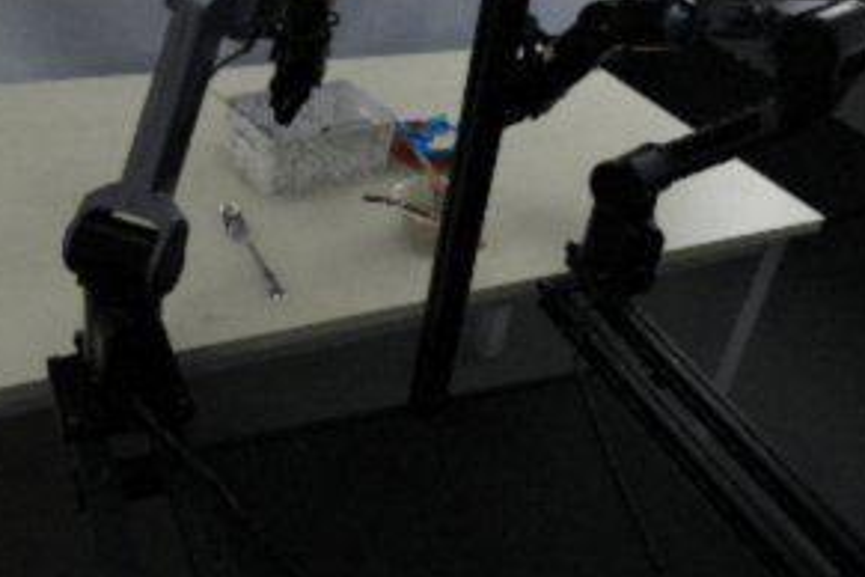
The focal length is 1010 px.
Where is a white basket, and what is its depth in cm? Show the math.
Pixel: (286, 173)
Opposite edges: (226, 149), (394, 124)
Size in the image = √((394 − 226)² + (149 − 124)²) = 170 px
Physical size ≈ 23.9 cm
Distance = focal length × physical size ÷ size in the image = 1010 × 23.9 ÷ 170 = 142.0 cm
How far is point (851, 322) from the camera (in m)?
2.720
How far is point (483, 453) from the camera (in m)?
1.050
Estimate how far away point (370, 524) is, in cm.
94.8
